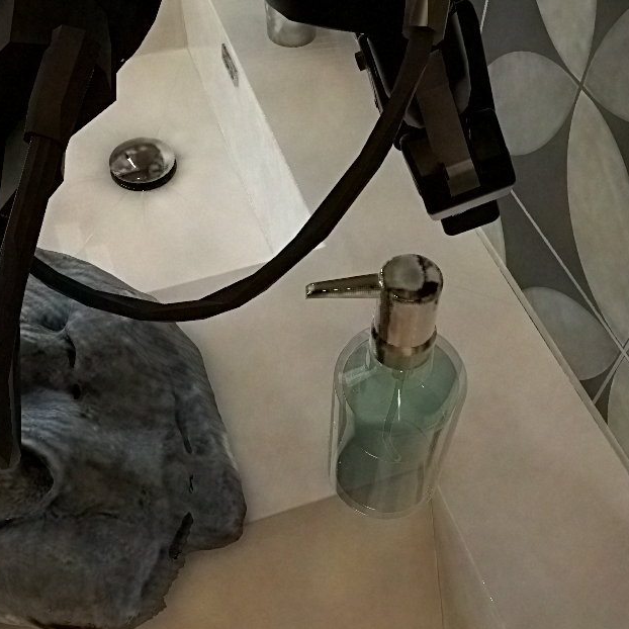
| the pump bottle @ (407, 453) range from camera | 0.392 m |
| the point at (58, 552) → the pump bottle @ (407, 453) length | 0.195 m |
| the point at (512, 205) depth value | 0.549 m |
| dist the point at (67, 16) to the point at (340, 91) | 0.592 m |
